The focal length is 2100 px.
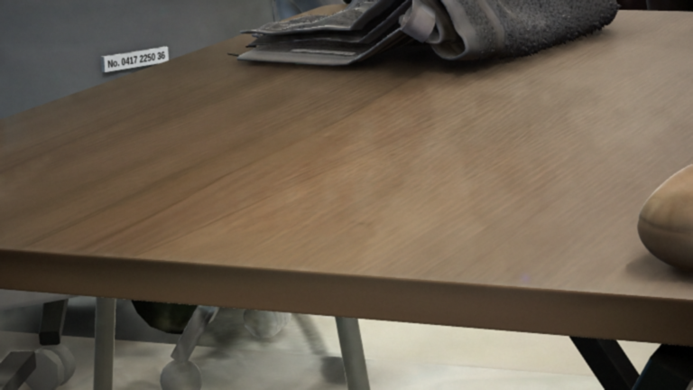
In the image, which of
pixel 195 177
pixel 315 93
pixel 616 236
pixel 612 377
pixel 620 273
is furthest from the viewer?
pixel 612 377

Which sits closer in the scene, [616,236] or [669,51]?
[616,236]

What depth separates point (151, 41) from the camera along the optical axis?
1.830 metres

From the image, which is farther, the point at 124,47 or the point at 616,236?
the point at 124,47

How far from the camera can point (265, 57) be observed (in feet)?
3.746

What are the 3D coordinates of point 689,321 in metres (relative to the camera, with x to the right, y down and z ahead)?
(0.109, 0.040, 0.666)

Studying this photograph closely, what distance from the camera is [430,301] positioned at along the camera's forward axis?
69.9 cm

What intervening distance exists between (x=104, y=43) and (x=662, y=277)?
1161mm

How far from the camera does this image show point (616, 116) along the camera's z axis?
3.161ft

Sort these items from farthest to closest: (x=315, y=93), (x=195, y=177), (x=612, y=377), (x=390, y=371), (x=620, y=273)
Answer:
(x=390, y=371), (x=612, y=377), (x=315, y=93), (x=195, y=177), (x=620, y=273)

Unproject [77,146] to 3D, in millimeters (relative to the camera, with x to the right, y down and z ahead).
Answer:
(-120, -22, 938)

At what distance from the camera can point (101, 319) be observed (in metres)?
2.331

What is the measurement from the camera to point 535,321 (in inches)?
27.00

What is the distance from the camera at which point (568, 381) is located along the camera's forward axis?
2898 millimetres

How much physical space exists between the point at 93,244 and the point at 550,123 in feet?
0.891

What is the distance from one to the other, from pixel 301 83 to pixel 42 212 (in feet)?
0.950

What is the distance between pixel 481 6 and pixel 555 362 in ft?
6.314

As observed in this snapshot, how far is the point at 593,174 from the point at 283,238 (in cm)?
15.2

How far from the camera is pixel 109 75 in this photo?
180.5cm

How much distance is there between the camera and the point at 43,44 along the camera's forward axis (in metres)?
1.767

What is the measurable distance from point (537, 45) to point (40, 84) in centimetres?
73.0

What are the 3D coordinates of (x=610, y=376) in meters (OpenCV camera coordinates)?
(0.171, 0.118, 1.358)

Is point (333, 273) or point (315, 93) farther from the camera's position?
point (315, 93)
